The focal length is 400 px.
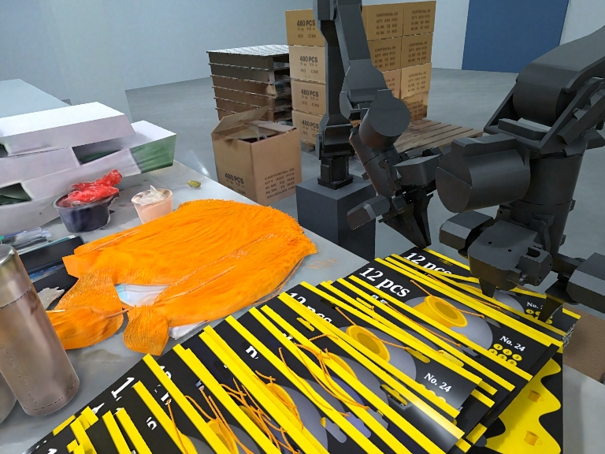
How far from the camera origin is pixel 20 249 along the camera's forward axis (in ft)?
2.526

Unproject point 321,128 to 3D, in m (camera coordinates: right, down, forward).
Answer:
(0.042, -0.214, 0.885)

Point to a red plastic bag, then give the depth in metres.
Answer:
(78, 199), 0.807 metres

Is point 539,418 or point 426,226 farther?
point 426,226

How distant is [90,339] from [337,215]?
1.820 ft

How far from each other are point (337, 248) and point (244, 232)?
0.165m

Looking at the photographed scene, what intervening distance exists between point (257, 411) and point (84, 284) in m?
0.413

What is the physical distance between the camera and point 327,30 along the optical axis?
0.768m

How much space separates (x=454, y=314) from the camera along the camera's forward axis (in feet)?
1.497

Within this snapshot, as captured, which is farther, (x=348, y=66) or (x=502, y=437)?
(x=348, y=66)

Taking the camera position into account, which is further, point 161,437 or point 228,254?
point 228,254

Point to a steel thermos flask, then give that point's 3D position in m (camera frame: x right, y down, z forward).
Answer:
[37,382], at (-0.276, 0.162, 0.421)

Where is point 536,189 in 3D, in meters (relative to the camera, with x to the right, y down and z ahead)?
(0.221, -0.035, 0.381)

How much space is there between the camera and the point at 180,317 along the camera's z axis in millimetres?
544

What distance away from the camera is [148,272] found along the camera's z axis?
0.631 m

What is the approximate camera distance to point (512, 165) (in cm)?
35.6

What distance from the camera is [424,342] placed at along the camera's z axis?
0.416 m

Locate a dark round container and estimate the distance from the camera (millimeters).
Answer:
[76, 224], 811 millimeters

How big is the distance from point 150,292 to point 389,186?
15.55 inches

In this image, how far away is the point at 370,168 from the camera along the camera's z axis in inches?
24.29
